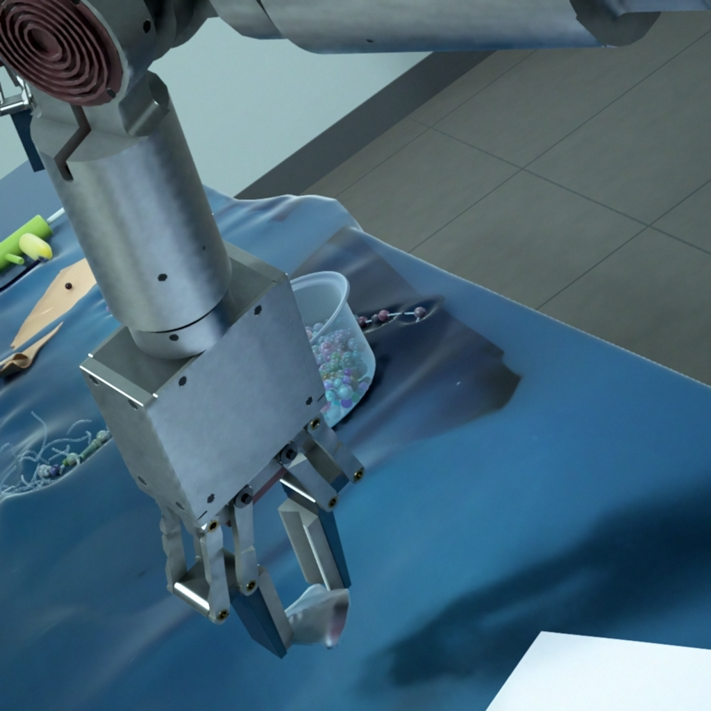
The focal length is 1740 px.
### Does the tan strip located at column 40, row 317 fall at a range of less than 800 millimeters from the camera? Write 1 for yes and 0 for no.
0

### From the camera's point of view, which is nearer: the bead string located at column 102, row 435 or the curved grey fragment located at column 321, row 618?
The curved grey fragment.

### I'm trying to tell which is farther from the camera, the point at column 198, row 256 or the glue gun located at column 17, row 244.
The glue gun located at column 17, row 244.

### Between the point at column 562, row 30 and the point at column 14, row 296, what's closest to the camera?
The point at column 562, row 30.

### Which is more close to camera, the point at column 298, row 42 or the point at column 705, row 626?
The point at column 298, row 42.

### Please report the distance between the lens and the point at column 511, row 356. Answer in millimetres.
1070 millimeters.

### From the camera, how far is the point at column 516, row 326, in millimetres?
1101 millimeters.

